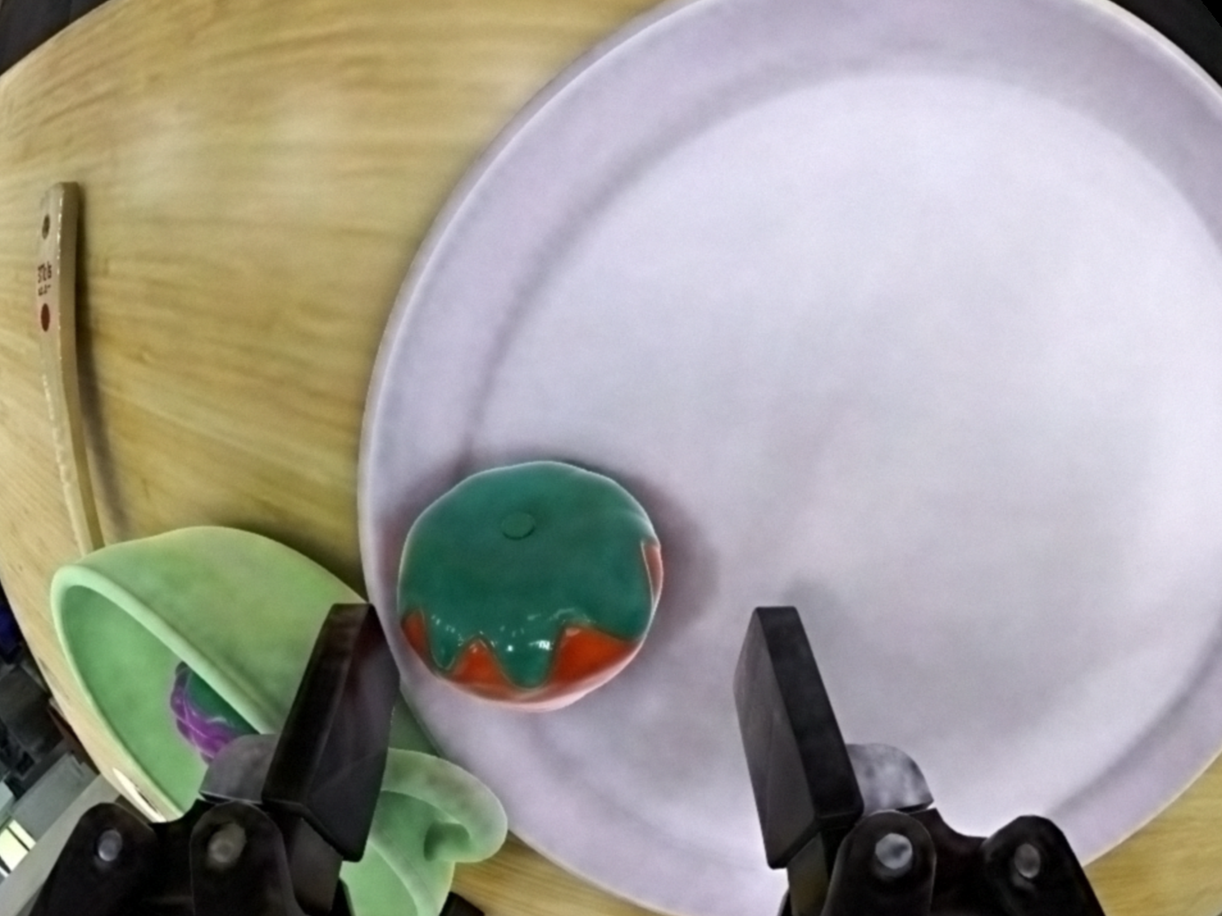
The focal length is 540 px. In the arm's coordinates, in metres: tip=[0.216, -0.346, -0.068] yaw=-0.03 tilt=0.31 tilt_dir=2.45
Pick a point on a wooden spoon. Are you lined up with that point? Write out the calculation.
Wooden spoon: pixel (71, 437)
Where the gripper would land: (594, 556)
Gap right in the picture ≈ -0.195 m
Gap up in the picture ≈ 0.021 m
Picture right, in the arm's axes = (cos(yaw), sin(yaw)) = (cos(-0.03), sin(-0.03)) = (1.000, -0.030)
Picture up, in the arm's axes = (-sin(yaw), cos(yaw)) = (0.030, 1.000)
Move = gap right · picture right + gap up · picture up = -0.195 · (1.000, -0.030) + 0.021 · (0.030, 1.000) = (-0.194, 0.027) m
Target = tip + move = (0.216, -0.346) + (-0.194, 0.027) = (0.022, -0.319) m
Length of the move = √((-0.194)² + 0.027²) = 0.196 m
Lined up (within 0.02 m)? 0.196 ≥ 0.02, so no
